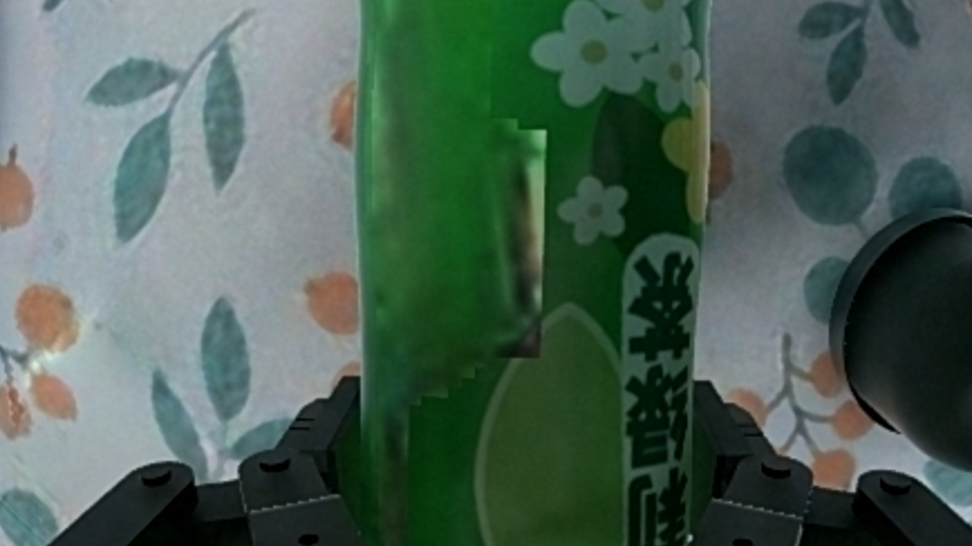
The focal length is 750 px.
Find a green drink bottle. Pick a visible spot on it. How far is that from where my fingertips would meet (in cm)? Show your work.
Where the fingertips would meet: pixel (525, 423), depth ≈ 15.4 cm
Green drink bottle: pixel (473, 32), depth ≈ 9.8 cm
Forward = object depth - fingertip depth = 9.8 - 15.4 = -5.6 cm
Right of the fingertips ≈ -0.6 cm
Down from the fingertips ≈ -5.8 cm
Total distance = √(forward² + right² + down²) = √((-5.6)² + (-0.6)² + (-5.8)²) = 8.1 cm
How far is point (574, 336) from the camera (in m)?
0.109
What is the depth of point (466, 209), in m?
0.103
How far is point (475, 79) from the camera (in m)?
0.099
